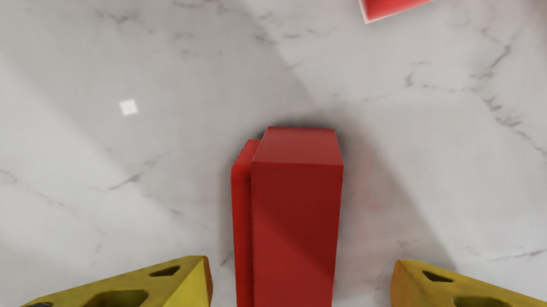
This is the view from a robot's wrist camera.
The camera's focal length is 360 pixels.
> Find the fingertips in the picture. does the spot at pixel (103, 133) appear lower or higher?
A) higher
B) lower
A) higher
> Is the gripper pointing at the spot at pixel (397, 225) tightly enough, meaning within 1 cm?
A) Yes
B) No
B) No
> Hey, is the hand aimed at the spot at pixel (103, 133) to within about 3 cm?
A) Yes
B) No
B) No
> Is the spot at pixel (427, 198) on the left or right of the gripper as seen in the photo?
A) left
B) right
B) right
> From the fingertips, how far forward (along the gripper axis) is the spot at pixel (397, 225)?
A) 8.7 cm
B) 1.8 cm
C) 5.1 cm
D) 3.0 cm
B) 1.8 cm
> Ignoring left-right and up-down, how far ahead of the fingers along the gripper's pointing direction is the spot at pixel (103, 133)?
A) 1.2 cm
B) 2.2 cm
B) 2.2 cm
